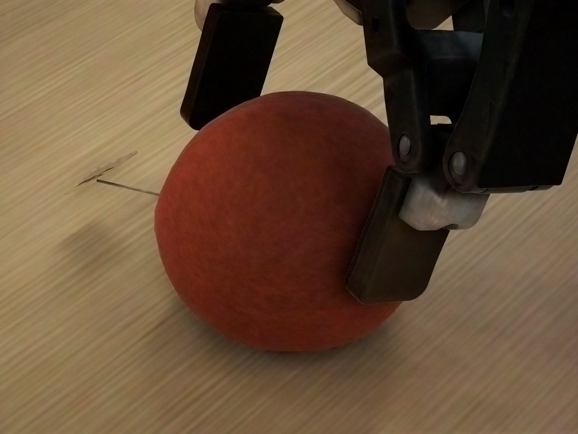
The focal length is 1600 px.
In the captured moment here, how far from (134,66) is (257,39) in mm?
116

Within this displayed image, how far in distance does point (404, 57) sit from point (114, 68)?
8.24 inches

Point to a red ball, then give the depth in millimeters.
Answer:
(238,204), 401 millimeters

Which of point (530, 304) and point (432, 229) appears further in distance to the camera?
point (530, 304)

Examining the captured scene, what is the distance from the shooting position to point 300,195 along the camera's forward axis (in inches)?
15.69

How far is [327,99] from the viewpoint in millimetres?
425

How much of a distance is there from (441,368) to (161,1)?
216 mm

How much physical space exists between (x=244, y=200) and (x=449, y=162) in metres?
0.062

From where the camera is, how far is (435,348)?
0.449m

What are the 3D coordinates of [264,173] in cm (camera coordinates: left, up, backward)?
(0.6, 1.1, -40.1)

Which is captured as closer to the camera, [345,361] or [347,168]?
[347,168]

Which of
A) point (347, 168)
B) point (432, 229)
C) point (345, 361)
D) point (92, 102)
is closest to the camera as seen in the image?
point (432, 229)

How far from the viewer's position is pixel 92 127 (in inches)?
20.94

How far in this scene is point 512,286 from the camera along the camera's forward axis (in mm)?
470

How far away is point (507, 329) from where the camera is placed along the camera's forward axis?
455 mm

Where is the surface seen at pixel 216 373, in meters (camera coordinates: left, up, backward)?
(0.020, -0.043, -0.441)

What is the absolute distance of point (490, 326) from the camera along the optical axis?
45.6cm

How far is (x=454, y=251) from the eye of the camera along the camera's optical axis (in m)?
0.483
